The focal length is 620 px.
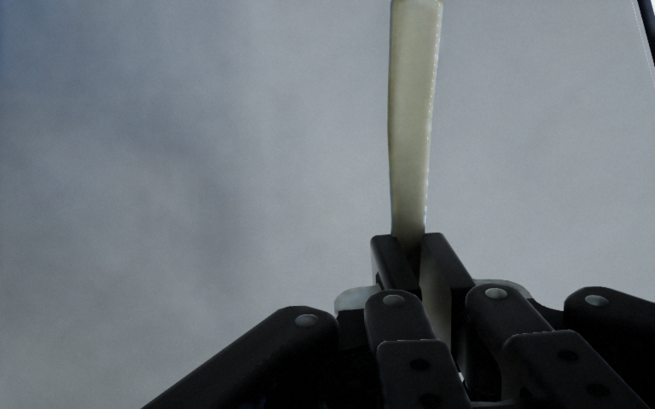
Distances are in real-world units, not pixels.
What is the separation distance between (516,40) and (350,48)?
0.06 m

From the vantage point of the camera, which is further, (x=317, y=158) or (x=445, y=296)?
(x=317, y=158)

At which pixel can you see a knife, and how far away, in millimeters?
[408, 201], 159 millimeters

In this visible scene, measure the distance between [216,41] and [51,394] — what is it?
0.608 feet

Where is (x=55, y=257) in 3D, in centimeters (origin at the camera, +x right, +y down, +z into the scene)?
(-11.1, 2.2, 25.1)

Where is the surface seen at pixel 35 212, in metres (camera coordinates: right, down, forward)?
(-0.113, 0.003, 0.240)

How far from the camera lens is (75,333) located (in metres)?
0.27

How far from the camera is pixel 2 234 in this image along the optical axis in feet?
0.80

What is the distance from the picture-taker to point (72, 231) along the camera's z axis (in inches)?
9.66

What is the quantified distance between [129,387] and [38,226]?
0.09m

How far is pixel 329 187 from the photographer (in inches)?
9.66

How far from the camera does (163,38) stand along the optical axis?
8.32 inches

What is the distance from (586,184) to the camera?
0.836ft

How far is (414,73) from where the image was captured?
0.465 ft

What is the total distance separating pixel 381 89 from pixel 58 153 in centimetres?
12.2

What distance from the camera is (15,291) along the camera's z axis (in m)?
0.26

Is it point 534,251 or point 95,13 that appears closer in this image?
point 95,13

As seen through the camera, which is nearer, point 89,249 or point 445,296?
point 445,296
